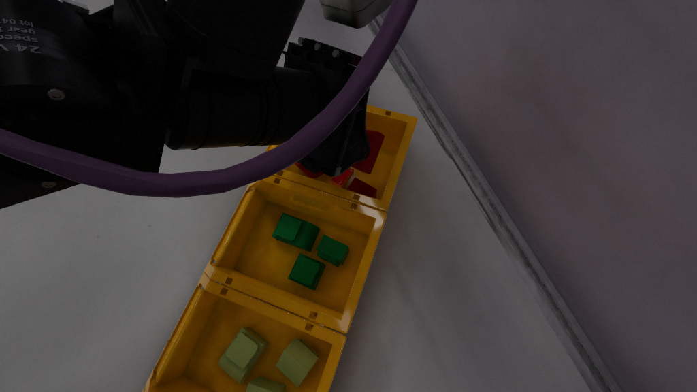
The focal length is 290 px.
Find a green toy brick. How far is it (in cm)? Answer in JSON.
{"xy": [311, 273], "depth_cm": 33.1}
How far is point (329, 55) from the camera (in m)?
0.223
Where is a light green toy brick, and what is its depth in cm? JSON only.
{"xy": [239, 361], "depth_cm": 30.4}
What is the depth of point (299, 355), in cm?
29.5
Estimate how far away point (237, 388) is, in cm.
31.6
